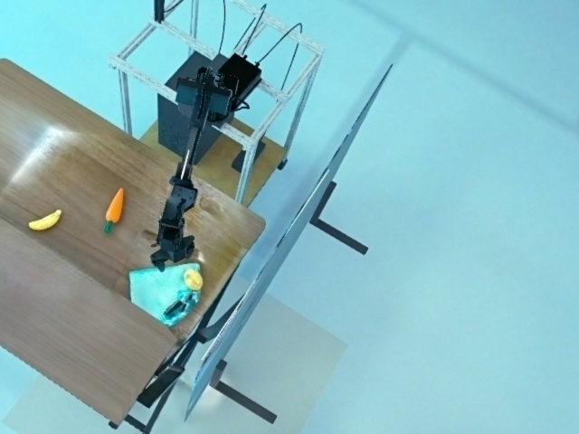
### Answer this for the image: the spot at [241, 68] closer to the camera than the yellow banana at [47, 222]?
no

### Answer this for the image: the spot at [112, 299] closer to the camera than the orange carrot at [118, 198]?
yes

### Answer this for the image: the yellow potato at [195, 278] closer to the camera than the spot at [359, 250]?
yes

